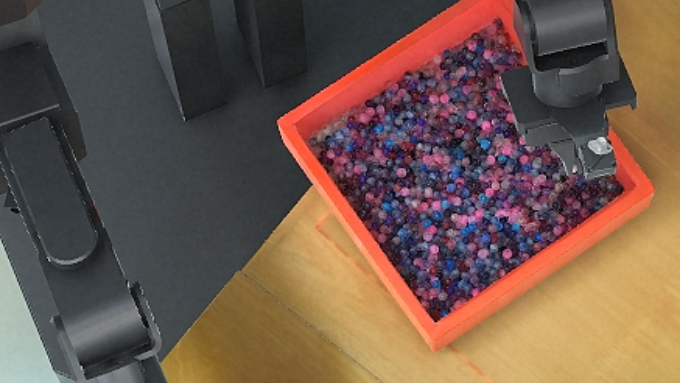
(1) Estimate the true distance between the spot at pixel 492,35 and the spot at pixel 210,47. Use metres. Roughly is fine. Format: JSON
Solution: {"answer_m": 0.4}
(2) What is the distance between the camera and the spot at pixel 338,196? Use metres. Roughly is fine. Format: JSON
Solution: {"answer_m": 2.3}
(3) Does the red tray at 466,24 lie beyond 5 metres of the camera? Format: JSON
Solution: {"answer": false}
